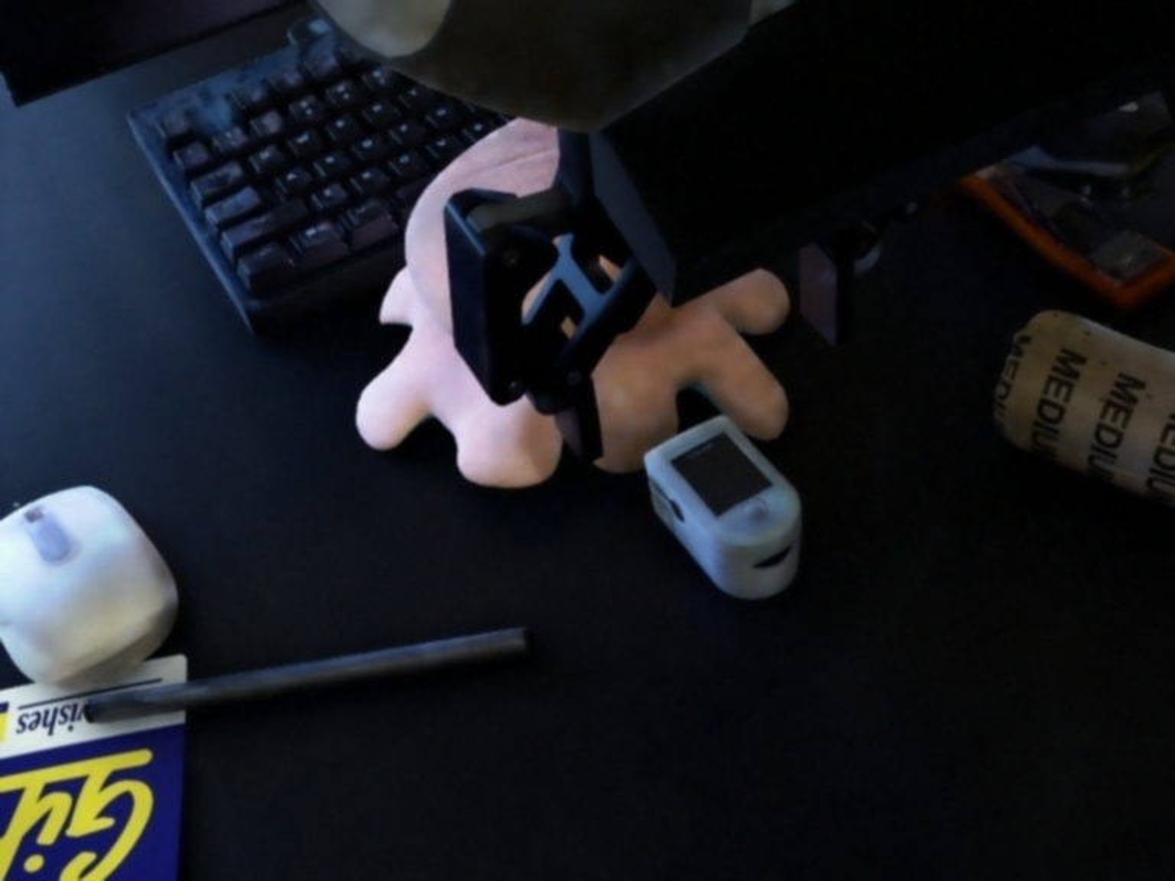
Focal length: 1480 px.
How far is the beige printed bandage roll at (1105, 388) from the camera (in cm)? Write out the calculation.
Physical span ≈ 5.0 cm
Endpoints: (1075, 469), (1126, 336)
Span in pixels = √((1126 − 1075)² + (469 − 336)²) = 142 px
Distance from the camera = focal length × physical span ÷ span in pixels = 1480 × 5.0 ÷ 142 = 52.1 cm
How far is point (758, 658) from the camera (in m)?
0.512
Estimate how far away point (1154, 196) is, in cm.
64.4
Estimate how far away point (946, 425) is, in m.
0.571
